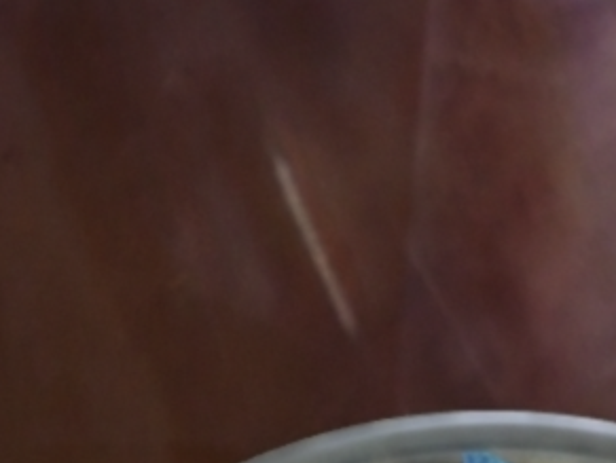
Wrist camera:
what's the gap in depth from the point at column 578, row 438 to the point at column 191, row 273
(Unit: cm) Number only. 9.6
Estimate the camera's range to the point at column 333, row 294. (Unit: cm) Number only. 32.0
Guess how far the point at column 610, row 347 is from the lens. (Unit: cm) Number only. 31.4
